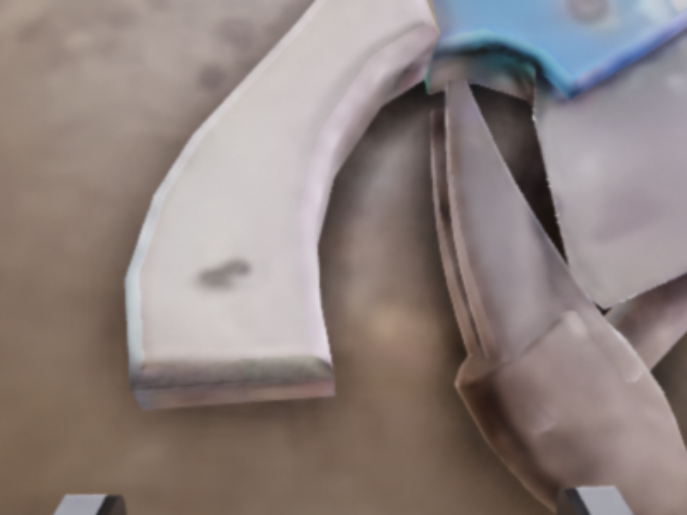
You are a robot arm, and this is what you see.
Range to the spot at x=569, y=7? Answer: 24.5 cm
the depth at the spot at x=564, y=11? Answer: 24.5 cm
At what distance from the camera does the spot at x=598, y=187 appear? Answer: 23.2 cm
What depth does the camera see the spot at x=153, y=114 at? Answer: 25.3 cm
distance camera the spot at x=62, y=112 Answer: 25.1 cm
